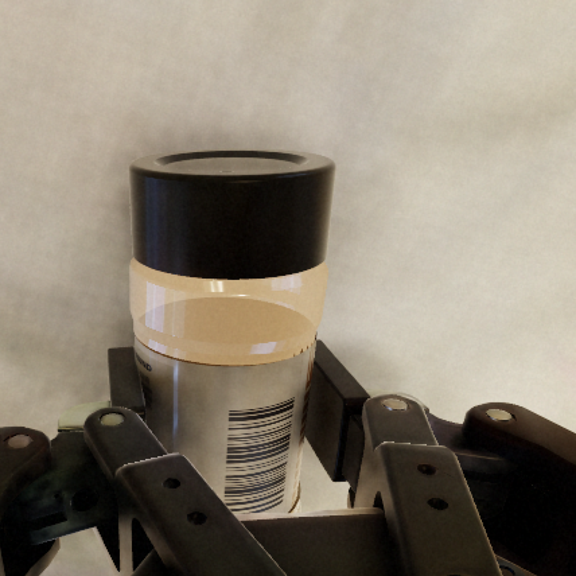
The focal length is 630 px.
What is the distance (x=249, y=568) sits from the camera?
77 millimetres

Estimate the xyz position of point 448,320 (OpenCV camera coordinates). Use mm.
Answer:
(45, 12, 209)

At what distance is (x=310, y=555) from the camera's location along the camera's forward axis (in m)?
0.091

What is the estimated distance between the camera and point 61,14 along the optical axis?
151 millimetres

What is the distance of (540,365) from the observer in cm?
21.6

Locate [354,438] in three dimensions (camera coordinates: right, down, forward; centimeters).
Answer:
(1.3, 3.3, 13.9)

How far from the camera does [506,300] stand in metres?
0.210

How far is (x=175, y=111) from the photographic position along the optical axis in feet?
0.543

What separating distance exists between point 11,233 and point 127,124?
41 millimetres

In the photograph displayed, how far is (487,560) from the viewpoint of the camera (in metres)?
0.086

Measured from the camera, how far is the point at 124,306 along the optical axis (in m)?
0.177

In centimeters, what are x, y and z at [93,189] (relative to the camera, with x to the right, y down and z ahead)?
(-5.1, -2.5, 16.4)

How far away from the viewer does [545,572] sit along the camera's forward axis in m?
0.123
